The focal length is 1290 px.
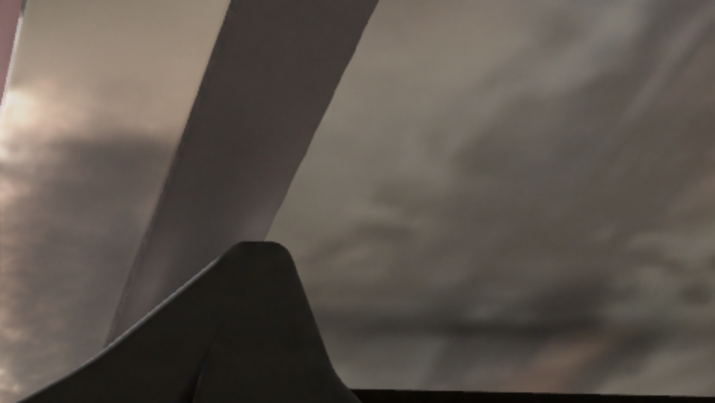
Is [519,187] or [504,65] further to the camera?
[519,187]

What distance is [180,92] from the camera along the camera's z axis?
244mm

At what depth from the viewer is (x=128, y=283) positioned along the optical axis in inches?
11.59

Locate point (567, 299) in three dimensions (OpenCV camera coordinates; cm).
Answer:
(16.5, 7.7, 100.8)

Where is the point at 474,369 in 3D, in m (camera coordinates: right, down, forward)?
(0.097, 0.139, 1.072)

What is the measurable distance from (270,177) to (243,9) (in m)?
0.05

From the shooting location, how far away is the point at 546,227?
0.92 meters

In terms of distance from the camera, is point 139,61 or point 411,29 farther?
point 411,29

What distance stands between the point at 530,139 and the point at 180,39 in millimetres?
617

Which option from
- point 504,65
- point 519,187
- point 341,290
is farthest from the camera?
point 341,290

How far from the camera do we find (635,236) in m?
0.95

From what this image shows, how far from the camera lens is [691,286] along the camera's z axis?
1.03 metres

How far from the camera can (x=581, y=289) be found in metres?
1.00

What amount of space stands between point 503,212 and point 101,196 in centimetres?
64.8

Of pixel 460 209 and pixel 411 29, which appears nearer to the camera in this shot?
pixel 411 29

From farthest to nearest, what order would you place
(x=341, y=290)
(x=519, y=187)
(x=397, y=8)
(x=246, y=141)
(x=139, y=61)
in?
(x=341, y=290)
(x=519, y=187)
(x=397, y=8)
(x=246, y=141)
(x=139, y=61)

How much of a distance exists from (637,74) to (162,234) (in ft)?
1.87

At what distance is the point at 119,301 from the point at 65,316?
13 millimetres

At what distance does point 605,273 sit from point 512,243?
0.10m

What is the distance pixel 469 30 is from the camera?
740mm

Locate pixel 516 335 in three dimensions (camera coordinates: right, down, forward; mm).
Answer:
(129, 108, 1039)

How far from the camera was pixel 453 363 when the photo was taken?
41.59 inches

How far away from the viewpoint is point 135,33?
23.0 centimetres
